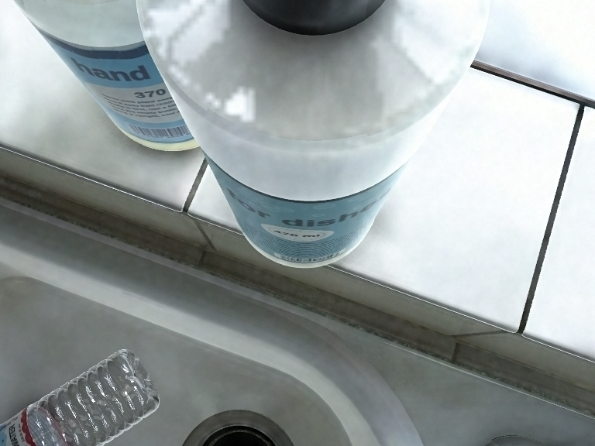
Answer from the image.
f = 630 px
Input: What is the depth value of the spot at pixel <257, 63> (inches)? A rough figure will do. Digits only.
Output: 4
Input: Estimate how far from the lens the spot at pixel <149, 271> is. Report lengths in inches. A rough figure will do. Digits only.
Output: 14
Input: The spot at pixel <572, 140> closer than 6.2 inches to the lens?
Output: No.
Input: Out of the spot at pixel <123, 114> and the spot at pixel <362, 137>, which is closer in?
Output: spot at pixel <362, 137>
